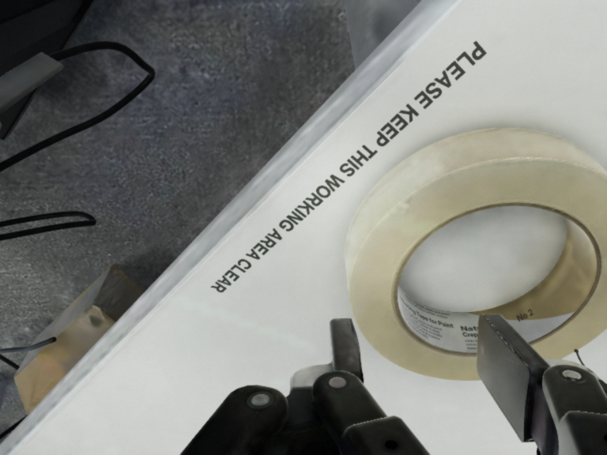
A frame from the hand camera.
> Calculate the distance from the spot at pixel (113,118) to the beige masking tape at pixel (433,170). Tell me briefly.
roughly 35.8 in
> For this image, is the spot at pixel (113,118) less than 20 in away from the camera? (yes/no)
No.
> What's the 3D distance the spot at pixel (133,1) to the spot at pixel (590,80)? Tell me briefly.
Looks like 33.1 in.
> What is the distance between the camera and the beige masking tape at pixel (433,170)? Tell me briefly.
Maybe 7.0 in.
> How far off is the spot at pixel (590,80) from whoever took this picture? Tell me briefly.
Roughly 7.0 in from the viewpoint.
> Range to the spot at pixel (200,214)? Tell me briefly.
Approximately 42.9 in.
